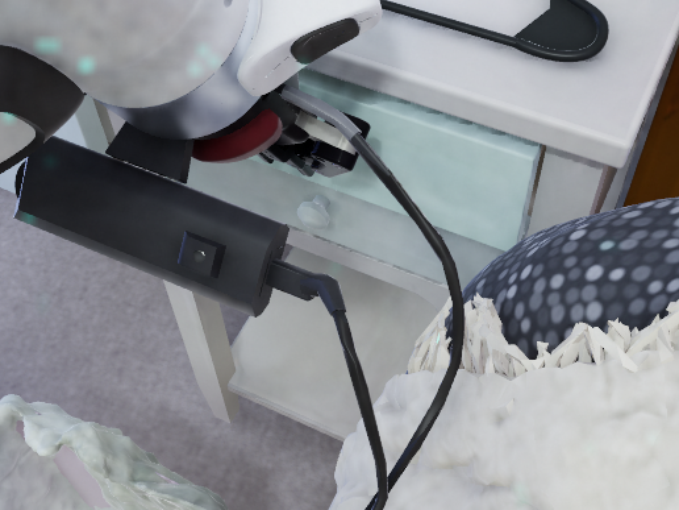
Give me the range from the camera to point 61,443.
Somewhere near 32 inches.
Depth of point 528,443 from the viewer?
Roughly 15 inches.
Depth estimate for the black clothes hanger at 587,24, please.
21 inches or so.
Not the pixel distance, the real one: how far is the black clothes hanger at 587,24 from point 283,318?
26 inches or so.
